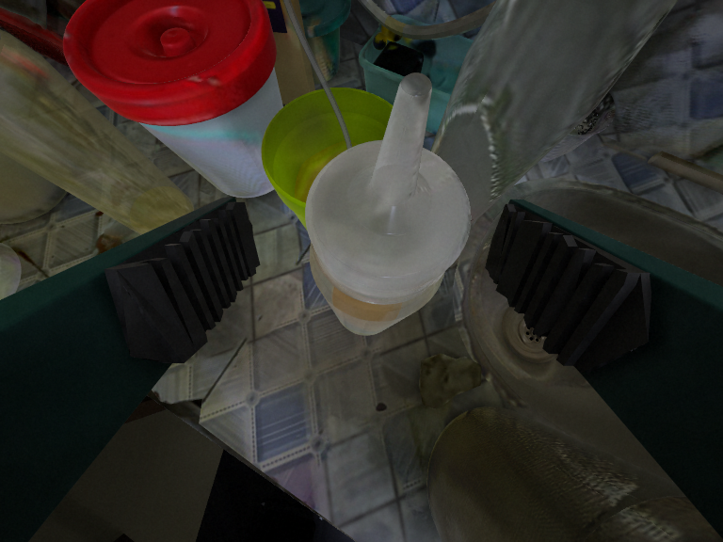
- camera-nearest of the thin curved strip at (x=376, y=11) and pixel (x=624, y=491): pixel (x=624, y=491)
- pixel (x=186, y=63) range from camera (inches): 7.5
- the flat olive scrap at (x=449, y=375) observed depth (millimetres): 265
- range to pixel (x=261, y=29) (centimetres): 19.3
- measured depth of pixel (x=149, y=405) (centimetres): 69.8
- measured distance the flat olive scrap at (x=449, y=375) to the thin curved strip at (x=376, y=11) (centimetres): 46.0
